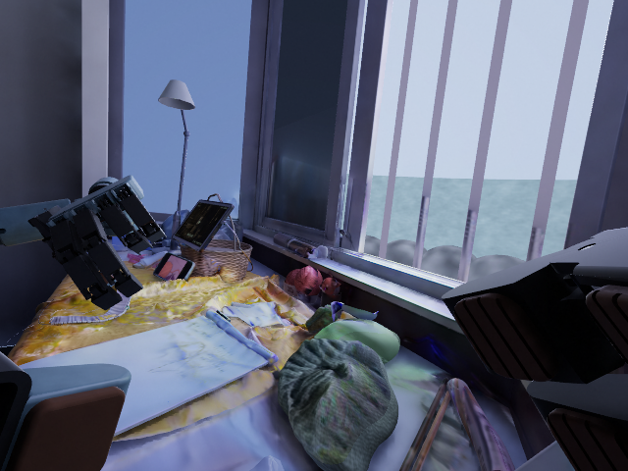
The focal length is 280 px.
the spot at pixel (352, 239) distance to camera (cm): 85.8
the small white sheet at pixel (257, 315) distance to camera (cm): 63.2
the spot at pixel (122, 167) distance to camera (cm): 142.1
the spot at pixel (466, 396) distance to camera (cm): 40.4
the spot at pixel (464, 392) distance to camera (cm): 41.2
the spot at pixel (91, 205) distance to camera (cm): 33.0
